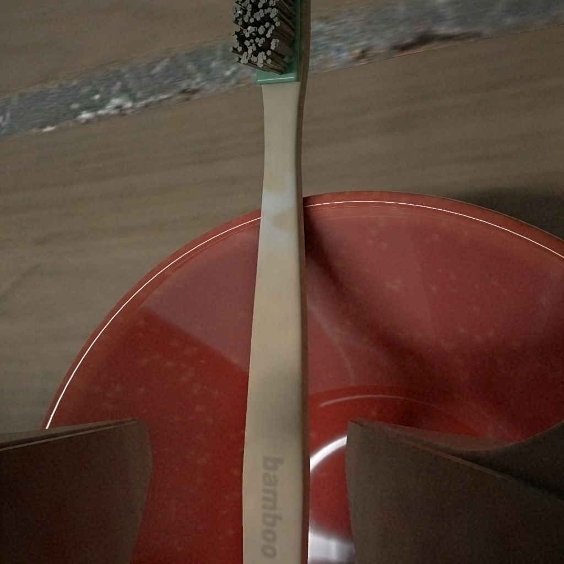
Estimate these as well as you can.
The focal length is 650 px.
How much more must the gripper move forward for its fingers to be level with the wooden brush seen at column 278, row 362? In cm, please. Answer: 2.5
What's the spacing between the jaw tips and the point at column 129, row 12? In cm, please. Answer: 19.8
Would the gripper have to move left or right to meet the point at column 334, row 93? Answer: right
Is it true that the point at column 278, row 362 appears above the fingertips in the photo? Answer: yep
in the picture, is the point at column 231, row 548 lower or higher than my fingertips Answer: lower
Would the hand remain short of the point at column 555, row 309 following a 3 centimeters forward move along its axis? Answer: nope
